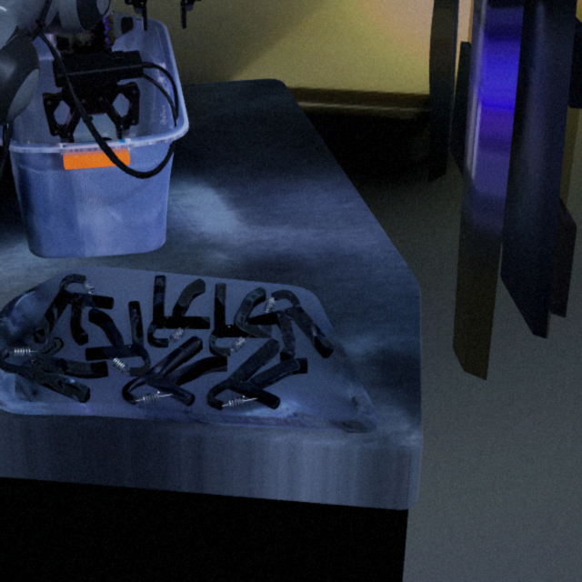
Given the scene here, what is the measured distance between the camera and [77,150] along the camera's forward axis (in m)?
2.25

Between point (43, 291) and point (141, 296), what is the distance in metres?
0.14

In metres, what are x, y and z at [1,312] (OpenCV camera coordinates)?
(-0.406, 0.030, 2.267)

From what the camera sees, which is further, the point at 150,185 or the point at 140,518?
the point at 150,185

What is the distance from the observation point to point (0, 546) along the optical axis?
225.5 cm

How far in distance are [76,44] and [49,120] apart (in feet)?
0.44

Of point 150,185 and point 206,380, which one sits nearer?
point 206,380

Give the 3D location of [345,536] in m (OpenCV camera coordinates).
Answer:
(0.073, 0.331, 2.179)

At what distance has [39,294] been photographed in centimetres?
230.3

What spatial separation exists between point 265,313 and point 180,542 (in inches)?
13.40

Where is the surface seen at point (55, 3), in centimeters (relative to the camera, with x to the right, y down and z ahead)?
(-28.3, -34.5, 194.2)

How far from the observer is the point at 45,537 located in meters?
2.24

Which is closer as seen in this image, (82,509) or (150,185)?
(82,509)

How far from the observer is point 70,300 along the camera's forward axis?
7.498ft

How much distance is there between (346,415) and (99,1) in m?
0.65

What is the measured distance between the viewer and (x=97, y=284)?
2.33 metres

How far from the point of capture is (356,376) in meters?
2.16

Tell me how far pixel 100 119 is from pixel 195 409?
71.5 centimetres

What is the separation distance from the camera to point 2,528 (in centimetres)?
223.5

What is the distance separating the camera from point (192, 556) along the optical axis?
2.23 metres

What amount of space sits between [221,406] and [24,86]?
1.720 feet
